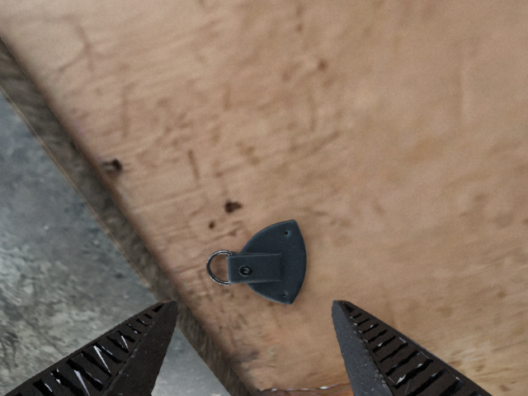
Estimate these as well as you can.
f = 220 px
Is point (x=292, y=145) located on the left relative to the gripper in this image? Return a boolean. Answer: False
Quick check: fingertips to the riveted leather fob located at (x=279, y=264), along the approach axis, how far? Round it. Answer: 2 cm
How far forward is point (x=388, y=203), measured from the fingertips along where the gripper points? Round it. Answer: 2 cm
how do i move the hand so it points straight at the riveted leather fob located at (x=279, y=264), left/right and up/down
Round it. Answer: 1 cm to the right and 0 cm up
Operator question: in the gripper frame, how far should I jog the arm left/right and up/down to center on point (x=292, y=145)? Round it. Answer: 2 cm to the right and 6 cm up
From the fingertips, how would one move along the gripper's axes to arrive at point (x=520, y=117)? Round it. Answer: 11 cm to the right, 7 cm up and 2 cm forward
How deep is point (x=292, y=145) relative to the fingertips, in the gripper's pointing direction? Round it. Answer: 2 cm
